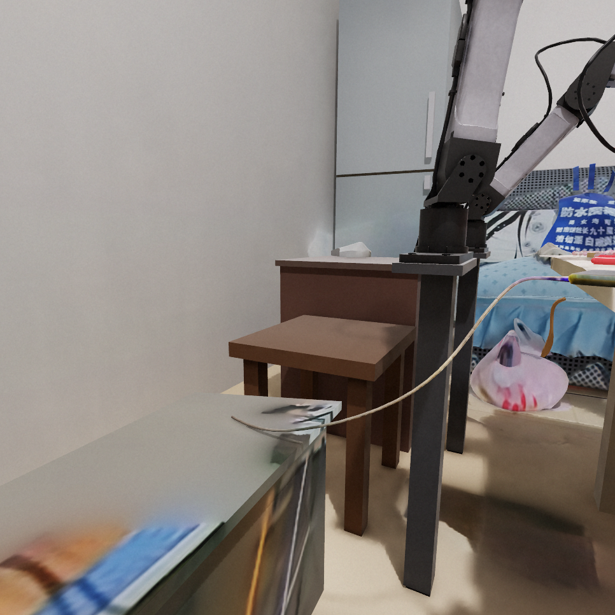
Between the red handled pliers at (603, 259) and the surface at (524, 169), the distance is 44.9 cm.
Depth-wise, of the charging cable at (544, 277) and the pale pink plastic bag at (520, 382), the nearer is the charging cable.
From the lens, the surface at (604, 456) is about 79.2 cm away.
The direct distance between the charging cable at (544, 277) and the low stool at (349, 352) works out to 41.1 cm.
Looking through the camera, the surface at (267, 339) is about 79.7 cm away.
